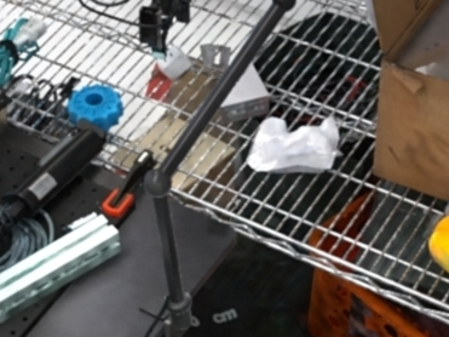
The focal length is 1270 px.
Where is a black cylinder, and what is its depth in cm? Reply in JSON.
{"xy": [52, 178], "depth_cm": 173.3}
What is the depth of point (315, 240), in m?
1.877
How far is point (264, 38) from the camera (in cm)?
142.3
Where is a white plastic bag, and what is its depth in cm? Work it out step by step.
Position in the image: (317, 142)
Edges: (251, 146), (337, 144)
Size in pixels = sqrt((337 - 251)^2 + (146 - 144)^2) = 86 px
Actual size: about 12.0 cm
Distance from the camera = focal length * actual size / size in pixels = 1270 * 12.0 / 86 = 177.2 cm
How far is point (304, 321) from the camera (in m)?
2.020
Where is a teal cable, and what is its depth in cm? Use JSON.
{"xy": [38, 29], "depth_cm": 204.0}
